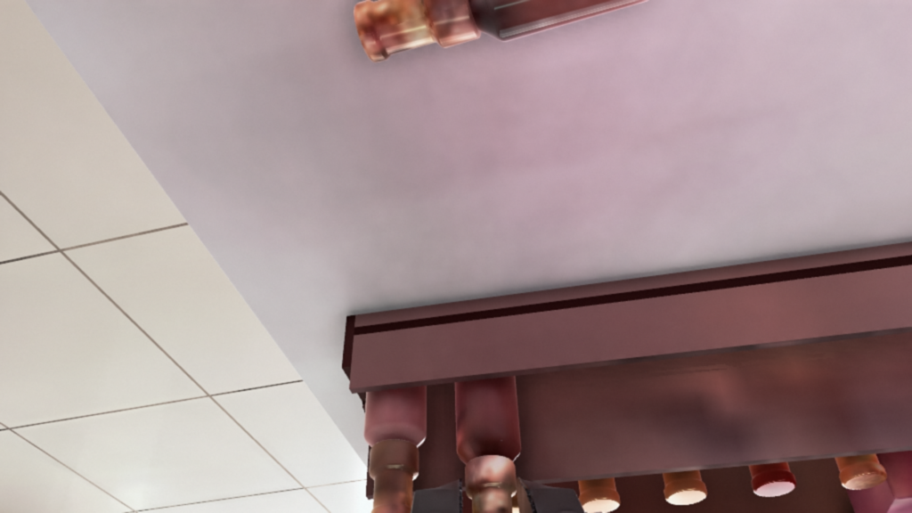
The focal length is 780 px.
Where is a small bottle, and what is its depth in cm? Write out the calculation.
Location: (483, 400)
Opposite edges: (456, 448), (520, 443)
Span in the image = √((520 − 456)² + (448 − 443)²) = 64 px
True span ≈ 1.9 cm
Distance from the camera = focal length × true span ÷ span in the image = 780 × 1.9 ÷ 64 = 23.2 cm
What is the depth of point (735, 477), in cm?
29.2
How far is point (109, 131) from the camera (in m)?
1.19
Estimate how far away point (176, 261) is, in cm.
142.6
